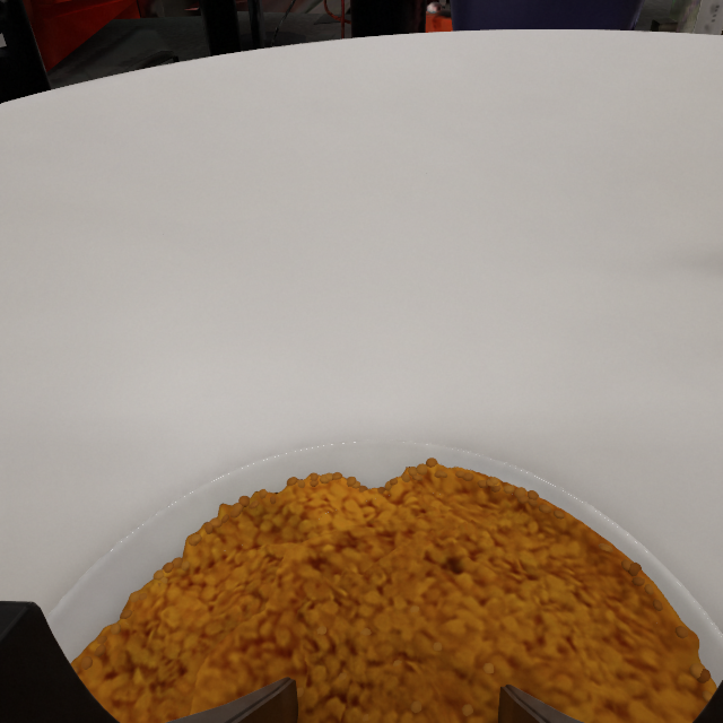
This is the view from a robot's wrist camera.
Input: How long would a straight line from the point at (411, 259) to the bowl at (150, 540) be, in inches? Answer in JSON.
Output: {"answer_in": 8.4}
Input: Is the point at (298, 435) or is the point at (411, 259) the farther one from the camera? Answer in JSON.
Output: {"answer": "point at (411, 259)"}
Input: Please compare the point at (345, 120) and the point at (512, 519) and say which is nearer to the camera. Answer in JSON.
Output: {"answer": "point at (512, 519)"}
